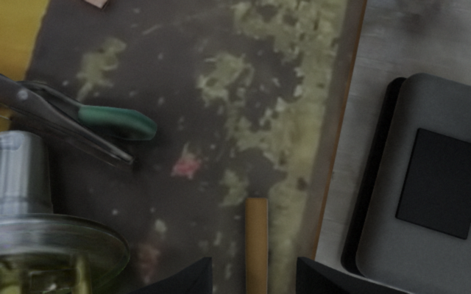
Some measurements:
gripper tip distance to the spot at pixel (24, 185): 8.3 cm
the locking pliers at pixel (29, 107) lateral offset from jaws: left: 8.6 cm
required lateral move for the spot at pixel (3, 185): left
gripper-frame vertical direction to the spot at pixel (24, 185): up
